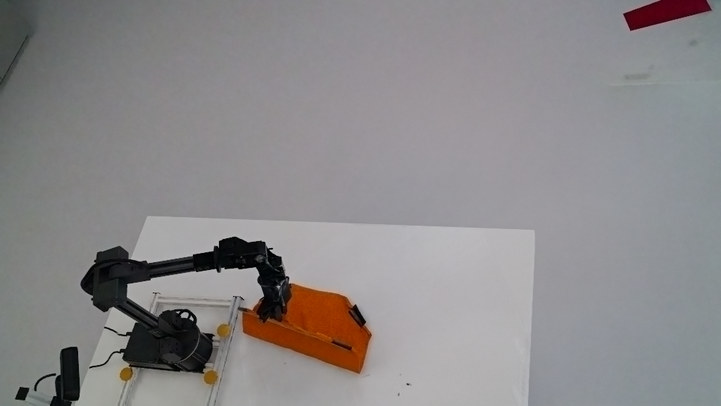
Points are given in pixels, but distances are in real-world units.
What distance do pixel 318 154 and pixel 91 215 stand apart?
1055 mm

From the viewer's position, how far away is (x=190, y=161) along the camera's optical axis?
108.59 inches

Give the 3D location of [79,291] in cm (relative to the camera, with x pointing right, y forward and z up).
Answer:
(-114.5, 255.4, -36.0)

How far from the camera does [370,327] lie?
1.327m

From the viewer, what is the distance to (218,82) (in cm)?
297.6

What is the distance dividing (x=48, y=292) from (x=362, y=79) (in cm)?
159.1

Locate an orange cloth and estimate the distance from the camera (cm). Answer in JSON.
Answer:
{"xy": [328, 323], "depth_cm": 135.7}

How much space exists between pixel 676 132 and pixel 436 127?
85.4 centimetres

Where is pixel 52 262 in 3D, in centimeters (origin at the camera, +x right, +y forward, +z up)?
(-131.5, 267.7, -25.4)

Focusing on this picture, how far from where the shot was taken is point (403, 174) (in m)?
2.406

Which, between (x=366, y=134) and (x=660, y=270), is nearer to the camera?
(x=660, y=270)

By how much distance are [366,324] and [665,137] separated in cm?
143.3

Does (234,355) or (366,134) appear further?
(366,134)

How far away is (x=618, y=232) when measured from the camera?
205.1cm

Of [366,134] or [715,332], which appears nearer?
[715,332]

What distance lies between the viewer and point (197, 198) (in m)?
2.636

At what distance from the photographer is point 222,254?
110.1cm

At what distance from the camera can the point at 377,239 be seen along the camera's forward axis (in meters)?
1.434
